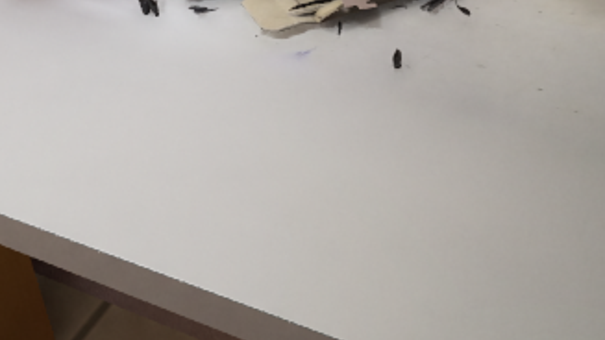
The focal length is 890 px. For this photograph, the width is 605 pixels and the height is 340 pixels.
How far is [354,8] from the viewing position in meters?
0.329

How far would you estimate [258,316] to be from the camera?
0.752ft

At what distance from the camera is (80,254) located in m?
0.249

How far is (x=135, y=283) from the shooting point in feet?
0.806

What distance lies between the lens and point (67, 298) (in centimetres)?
120.9
